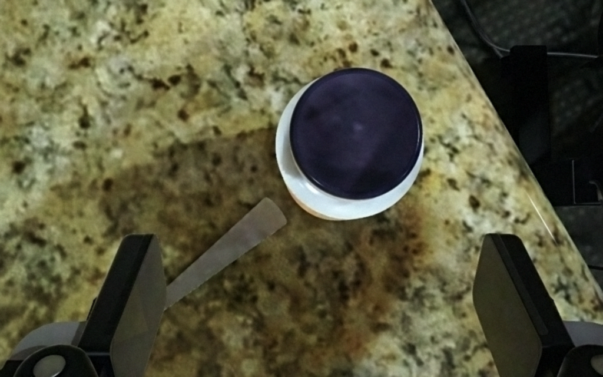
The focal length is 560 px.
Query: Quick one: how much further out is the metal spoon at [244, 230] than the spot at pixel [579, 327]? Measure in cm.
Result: 15.8 cm
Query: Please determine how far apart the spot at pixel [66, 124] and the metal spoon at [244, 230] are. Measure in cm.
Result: 10.1 cm
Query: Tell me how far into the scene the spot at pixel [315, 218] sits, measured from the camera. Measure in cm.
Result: 26.8 cm
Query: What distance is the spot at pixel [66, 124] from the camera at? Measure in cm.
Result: 27.1 cm
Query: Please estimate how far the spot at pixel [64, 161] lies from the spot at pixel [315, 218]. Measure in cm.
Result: 12.5 cm
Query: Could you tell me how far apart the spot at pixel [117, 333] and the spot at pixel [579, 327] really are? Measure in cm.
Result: 8.7 cm
